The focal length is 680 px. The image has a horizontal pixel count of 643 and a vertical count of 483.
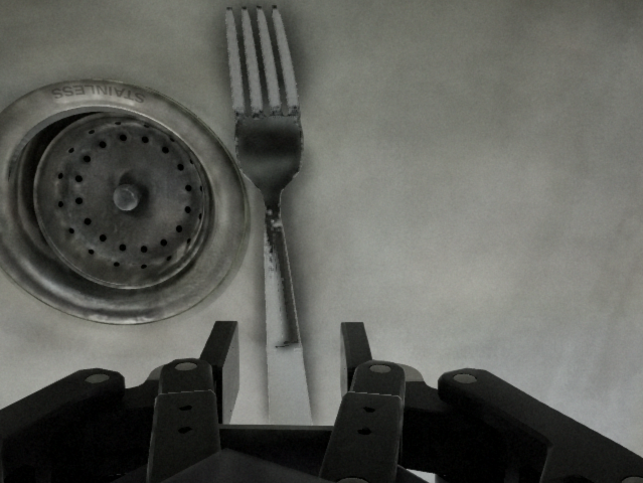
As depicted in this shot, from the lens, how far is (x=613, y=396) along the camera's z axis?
0.32 meters

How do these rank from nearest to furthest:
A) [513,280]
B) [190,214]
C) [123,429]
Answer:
[123,429]
[513,280]
[190,214]

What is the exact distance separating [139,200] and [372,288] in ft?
0.37

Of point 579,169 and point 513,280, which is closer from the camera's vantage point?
point 579,169

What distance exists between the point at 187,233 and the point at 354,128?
0.10m

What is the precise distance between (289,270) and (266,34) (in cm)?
9.9

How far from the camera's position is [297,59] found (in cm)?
24.9

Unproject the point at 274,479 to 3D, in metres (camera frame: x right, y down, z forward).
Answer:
(-0.005, 0.024, 0.069)

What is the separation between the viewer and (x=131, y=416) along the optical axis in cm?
14.9

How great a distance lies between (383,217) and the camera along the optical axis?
0.925 ft

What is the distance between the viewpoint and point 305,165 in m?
0.27

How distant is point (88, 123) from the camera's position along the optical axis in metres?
0.29

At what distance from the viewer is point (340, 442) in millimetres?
116

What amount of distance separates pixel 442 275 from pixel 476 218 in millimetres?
30

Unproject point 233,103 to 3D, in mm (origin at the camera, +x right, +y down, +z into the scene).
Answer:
(-33, -52, 255)

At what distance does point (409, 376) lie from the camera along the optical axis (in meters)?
0.17

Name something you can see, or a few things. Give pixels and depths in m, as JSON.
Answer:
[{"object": "sink strainer", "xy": [104, 197], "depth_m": 0.317}, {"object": "fork", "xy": [271, 136], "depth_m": 0.264}]

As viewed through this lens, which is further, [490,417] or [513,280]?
[513,280]
